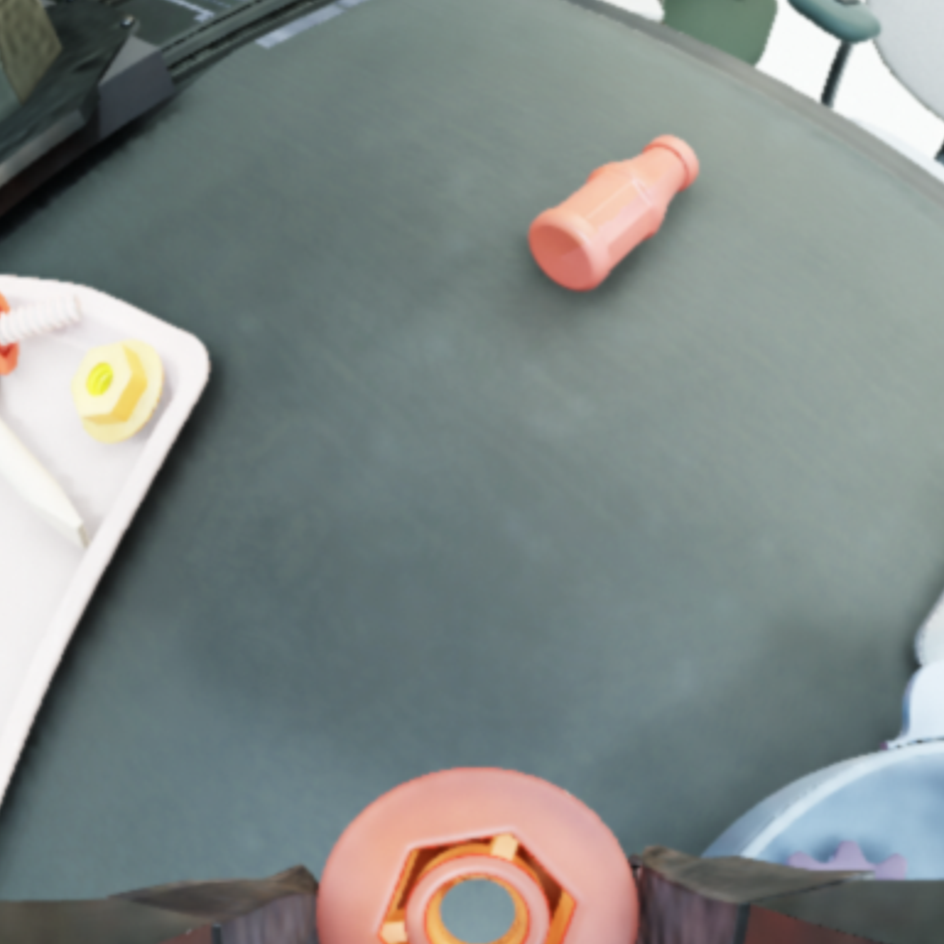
[INFO] alignment offset from the gripper axis to the toy nut located at x=116, y=386: left by 112 mm and up by 82 mm
[INFO] the red toy bottle left or right of hand: right
[INFO] Aim at the red toy bottle image vertical direction: up
